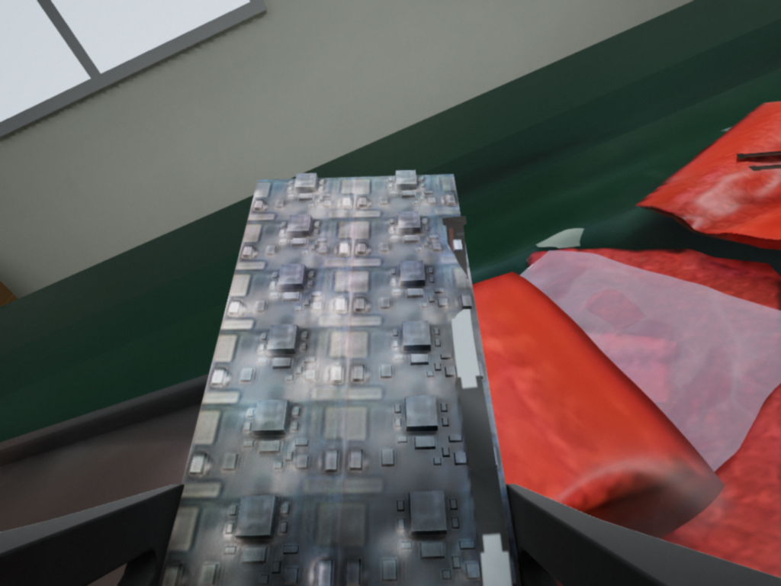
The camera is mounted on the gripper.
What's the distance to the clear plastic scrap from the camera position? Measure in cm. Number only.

33.6

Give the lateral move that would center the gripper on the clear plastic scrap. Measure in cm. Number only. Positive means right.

+13.9

